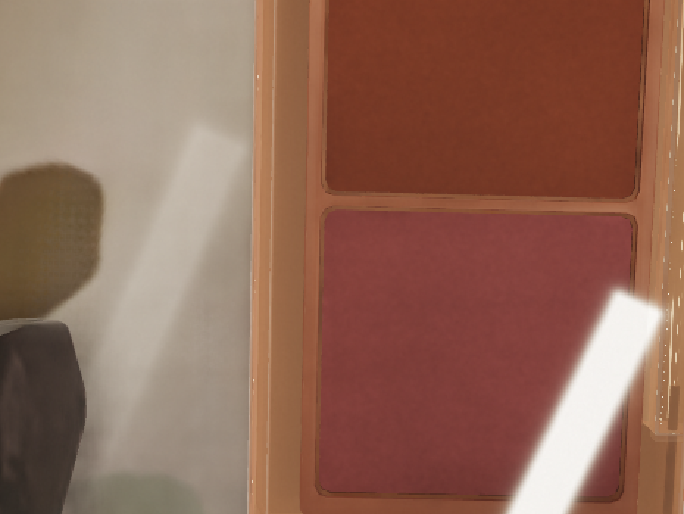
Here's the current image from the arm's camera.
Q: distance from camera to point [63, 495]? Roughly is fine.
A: 0.10 m
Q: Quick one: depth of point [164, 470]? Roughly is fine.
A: 0.12 m
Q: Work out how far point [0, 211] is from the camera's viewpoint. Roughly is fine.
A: 0.12 m
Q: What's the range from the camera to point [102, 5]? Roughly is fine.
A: 0.11 m
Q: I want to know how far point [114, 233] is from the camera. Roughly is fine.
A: 0.12 m
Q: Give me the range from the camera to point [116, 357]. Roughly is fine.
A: 0.12 m
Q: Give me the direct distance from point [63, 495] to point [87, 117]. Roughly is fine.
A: 0.04 m
